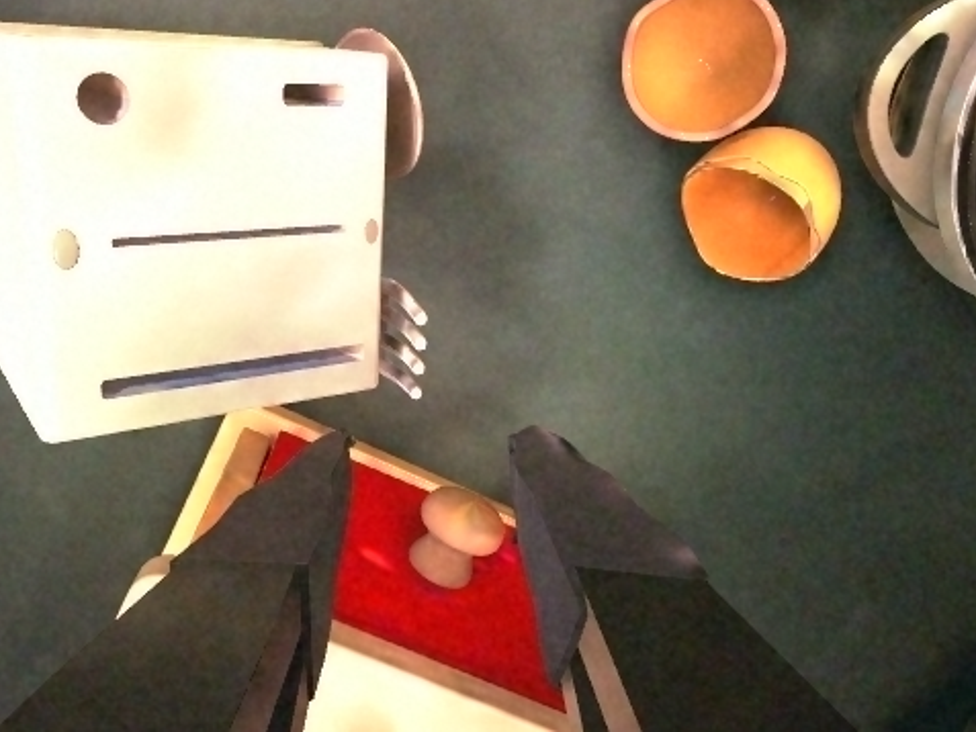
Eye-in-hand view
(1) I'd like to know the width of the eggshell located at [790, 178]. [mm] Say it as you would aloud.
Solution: Forty-four millimetres
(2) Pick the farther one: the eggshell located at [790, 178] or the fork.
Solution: The eggshell
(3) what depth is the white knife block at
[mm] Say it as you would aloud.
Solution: One hundred sixty-four millimetres
